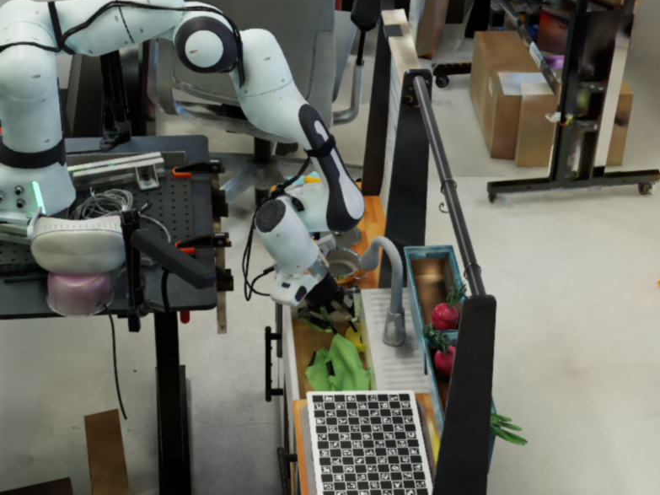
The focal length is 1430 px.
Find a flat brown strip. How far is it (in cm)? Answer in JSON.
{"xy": [102, 446], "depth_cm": 313.6}
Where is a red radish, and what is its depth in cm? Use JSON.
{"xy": [443, 317], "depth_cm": 266.2}
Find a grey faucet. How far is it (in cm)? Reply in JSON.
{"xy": [395, 298], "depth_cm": 276.9}
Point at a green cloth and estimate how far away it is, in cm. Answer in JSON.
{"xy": [332, 374], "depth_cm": 283.0}
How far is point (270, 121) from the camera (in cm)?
270.7
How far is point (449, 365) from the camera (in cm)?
255.7
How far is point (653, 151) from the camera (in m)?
4.577
